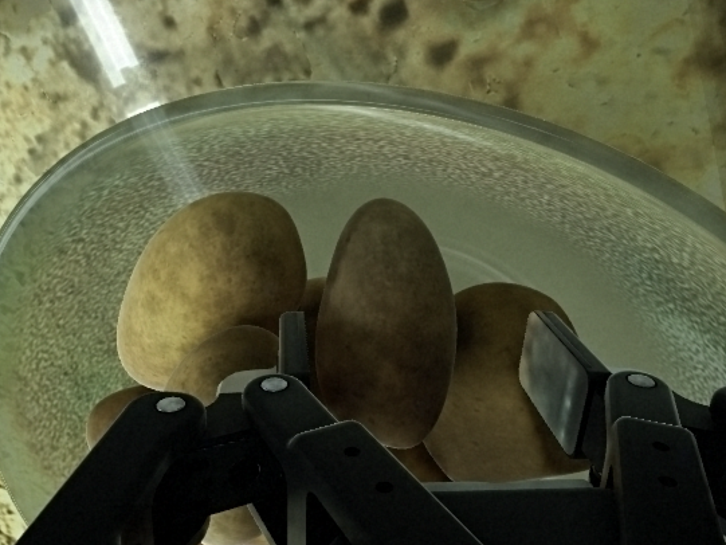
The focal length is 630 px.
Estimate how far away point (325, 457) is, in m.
0.090
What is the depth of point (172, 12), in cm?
24.2
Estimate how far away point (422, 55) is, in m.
0.224
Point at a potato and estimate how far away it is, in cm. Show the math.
Pixel: (365, 352)
Opposite edges: (319, 311), (456, 333)
Span in pixels = √((456 - 319)² + (333 - 311)²) = 139 px
Actual span ≈ 4.6 cm
Depth = focal length × actual span / span in pixels = 630 × 4.6 / 139 = 20.8 cm
